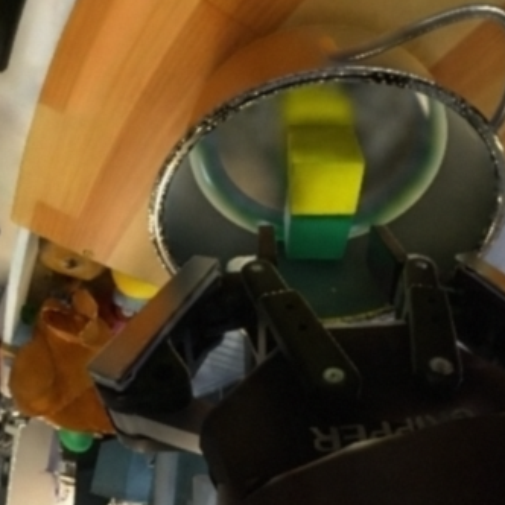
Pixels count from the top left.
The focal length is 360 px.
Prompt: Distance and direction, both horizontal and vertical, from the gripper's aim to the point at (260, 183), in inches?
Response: left 1.1 inches and up 0.8 inches

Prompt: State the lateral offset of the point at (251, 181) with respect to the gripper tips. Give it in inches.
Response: left 1.3 inches

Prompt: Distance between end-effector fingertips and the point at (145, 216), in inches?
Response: 4.1 inches

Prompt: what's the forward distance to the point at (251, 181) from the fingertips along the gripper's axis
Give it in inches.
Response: 1.0 inches

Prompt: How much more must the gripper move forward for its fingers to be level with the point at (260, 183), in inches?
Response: 1.0 inches

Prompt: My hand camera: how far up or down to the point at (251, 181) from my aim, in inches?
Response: up 0.8 inches

